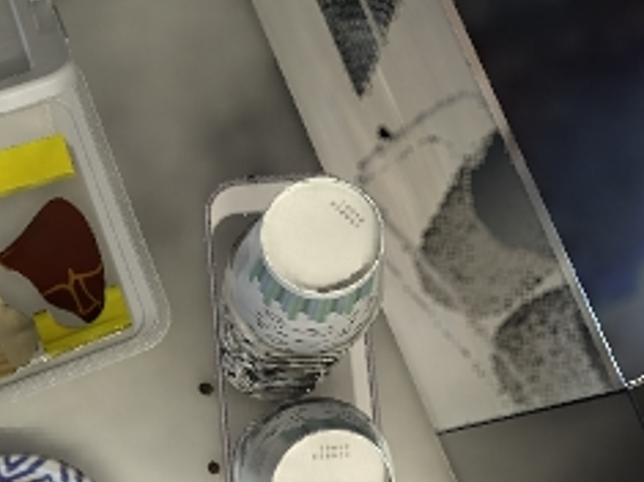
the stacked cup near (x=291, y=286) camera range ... 23.0 in
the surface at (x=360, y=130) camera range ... 30.4 in
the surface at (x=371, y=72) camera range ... 27.3 in
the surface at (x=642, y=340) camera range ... 19.1 in
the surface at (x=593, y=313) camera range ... 19.1 in
